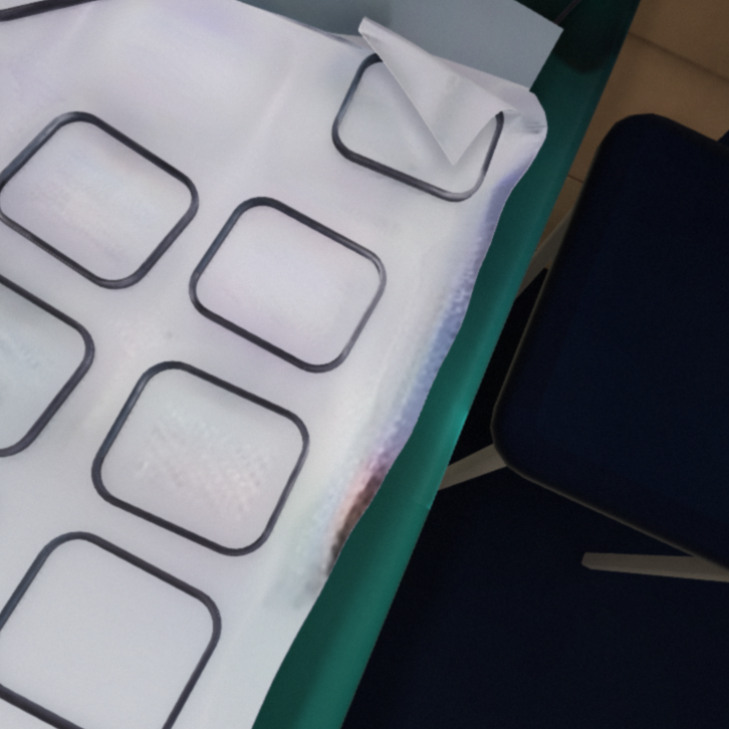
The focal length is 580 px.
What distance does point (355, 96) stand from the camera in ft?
0.55

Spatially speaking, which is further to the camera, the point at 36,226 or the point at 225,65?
the point at 225,65

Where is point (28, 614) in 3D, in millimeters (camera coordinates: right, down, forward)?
(-72, 54, 120)

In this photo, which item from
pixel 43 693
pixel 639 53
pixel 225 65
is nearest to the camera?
pixel 43 693

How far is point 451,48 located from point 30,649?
226 millimetres

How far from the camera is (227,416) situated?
0.14 meters

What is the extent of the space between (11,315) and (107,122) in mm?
57

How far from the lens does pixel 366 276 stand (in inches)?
6.01

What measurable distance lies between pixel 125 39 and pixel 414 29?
0.343 ft

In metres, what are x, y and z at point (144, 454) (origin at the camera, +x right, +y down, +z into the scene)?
(-0.051, 0.021, 0.133)

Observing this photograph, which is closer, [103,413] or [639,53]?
[103,413]

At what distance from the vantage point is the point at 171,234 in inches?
5.79

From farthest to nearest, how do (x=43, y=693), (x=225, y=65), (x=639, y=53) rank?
(x=639, y=53)
(x=225, y=65)
(x=43, y=693)

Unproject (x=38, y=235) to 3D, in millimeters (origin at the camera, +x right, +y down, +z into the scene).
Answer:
(-80, -31, 146)

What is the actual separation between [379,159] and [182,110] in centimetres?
5.4

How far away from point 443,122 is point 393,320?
0.06 m

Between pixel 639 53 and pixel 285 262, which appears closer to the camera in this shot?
pixel 285 262

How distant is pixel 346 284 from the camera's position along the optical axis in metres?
0.15

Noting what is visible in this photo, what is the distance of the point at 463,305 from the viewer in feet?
0.49

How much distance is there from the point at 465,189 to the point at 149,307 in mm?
89

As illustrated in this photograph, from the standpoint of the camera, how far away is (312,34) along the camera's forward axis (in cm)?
17.3

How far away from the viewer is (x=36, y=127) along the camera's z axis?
154 millimetres

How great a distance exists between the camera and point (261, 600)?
0.13 m
